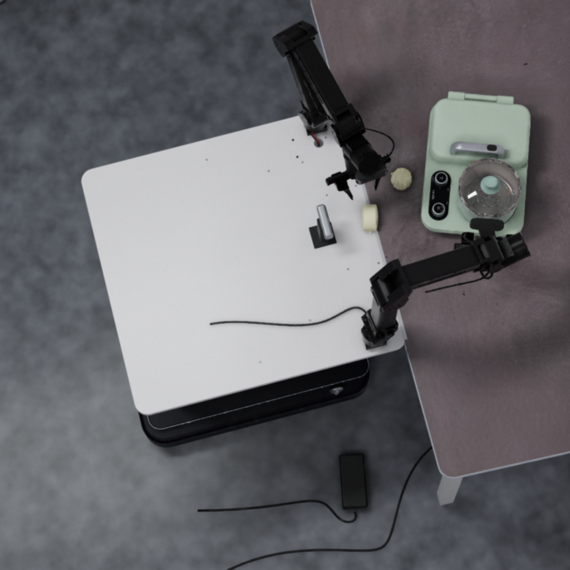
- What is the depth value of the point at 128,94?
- ~520 centimeters
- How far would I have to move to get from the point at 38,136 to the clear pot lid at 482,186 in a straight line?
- ~169 centimeters
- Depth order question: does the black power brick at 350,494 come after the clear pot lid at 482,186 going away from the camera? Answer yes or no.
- Yes
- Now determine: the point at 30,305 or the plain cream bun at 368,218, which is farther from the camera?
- The point at 30,305
